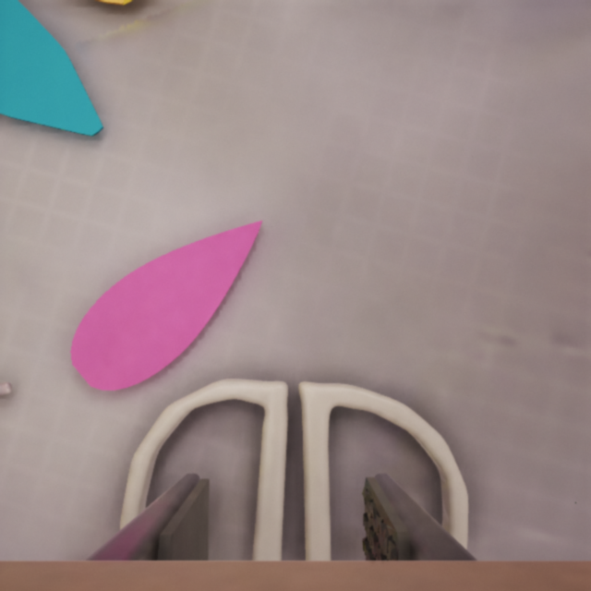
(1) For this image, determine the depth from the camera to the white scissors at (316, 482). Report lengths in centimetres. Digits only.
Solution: 16.2
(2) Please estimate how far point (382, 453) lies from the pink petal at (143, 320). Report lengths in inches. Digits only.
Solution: 2.9
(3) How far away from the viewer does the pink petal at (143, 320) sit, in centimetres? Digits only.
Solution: 17.4
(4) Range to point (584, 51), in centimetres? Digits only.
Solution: 18.4
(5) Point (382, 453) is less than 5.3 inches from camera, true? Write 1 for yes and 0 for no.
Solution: 0
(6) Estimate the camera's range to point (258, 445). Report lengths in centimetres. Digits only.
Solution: 17.4
